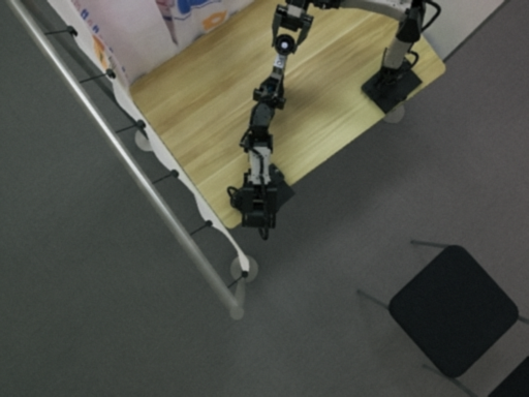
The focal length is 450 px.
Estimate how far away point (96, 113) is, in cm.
74.2
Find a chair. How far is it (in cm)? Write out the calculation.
Location: (463, 326)
Opposite edges: (416, 344), (490, 276)
Apparent size = sqrt((490 - 416)^2 + (344 - 276)^2) = 100 px
Actual size ≈ 41.6 cm
Depth = focal length * actual size / apparent size = 450 * 41.6 / 100 = 187.2 cm
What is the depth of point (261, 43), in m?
1.653
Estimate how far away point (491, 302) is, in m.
1.854
